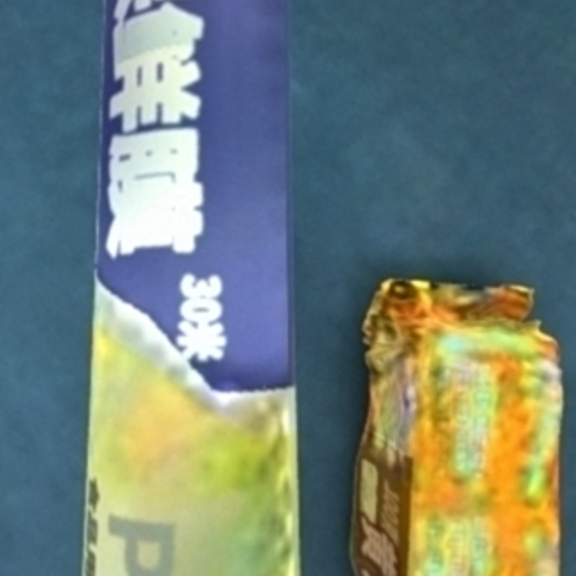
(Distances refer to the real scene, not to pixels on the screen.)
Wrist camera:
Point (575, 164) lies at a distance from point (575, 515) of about 0.142 metres.
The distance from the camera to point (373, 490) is 0.201 metres.
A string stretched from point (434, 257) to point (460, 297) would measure 0.032 metres.
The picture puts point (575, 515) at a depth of 0.227 metres.
